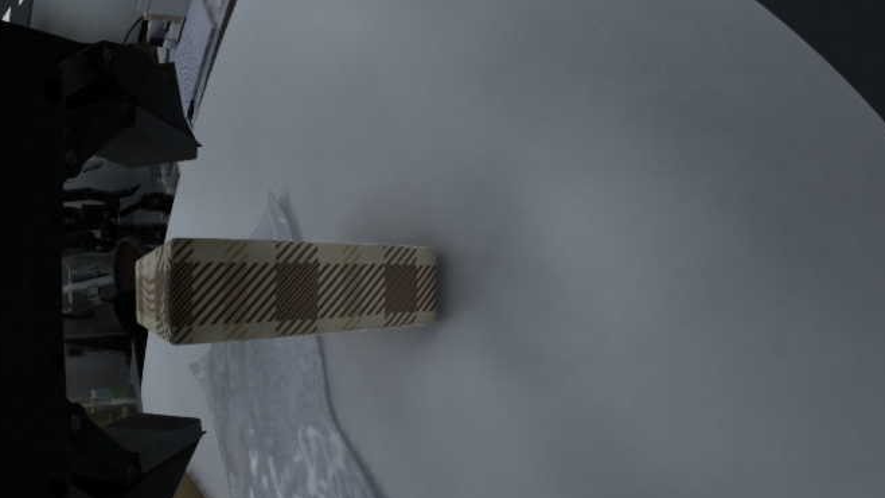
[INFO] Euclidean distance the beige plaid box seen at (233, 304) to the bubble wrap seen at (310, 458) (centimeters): 17.2
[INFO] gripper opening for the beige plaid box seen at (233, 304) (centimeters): 3.1
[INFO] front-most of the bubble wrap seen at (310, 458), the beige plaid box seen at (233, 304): beige plaid box
